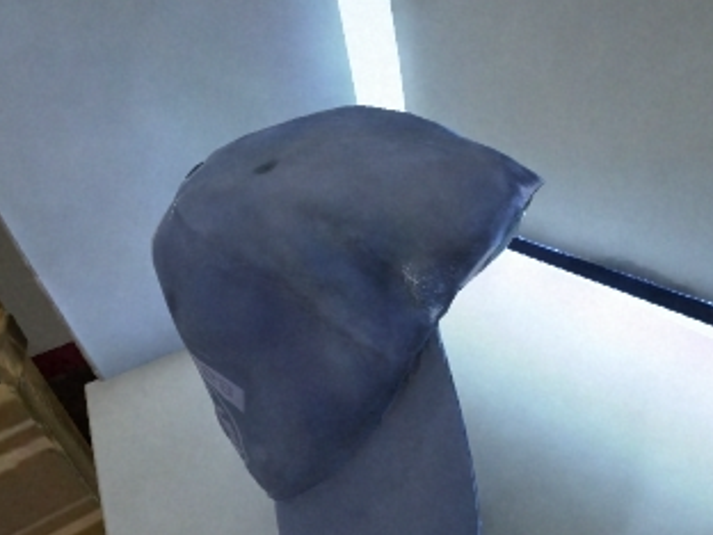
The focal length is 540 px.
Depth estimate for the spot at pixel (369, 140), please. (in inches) 7.9 inches
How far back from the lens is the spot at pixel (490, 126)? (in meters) 0.450 meters
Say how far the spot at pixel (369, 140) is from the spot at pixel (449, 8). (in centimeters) 29.7 centimeters
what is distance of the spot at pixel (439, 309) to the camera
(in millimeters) 194 millimeters
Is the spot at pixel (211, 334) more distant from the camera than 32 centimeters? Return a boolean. false
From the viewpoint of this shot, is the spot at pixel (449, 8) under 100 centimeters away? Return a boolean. true
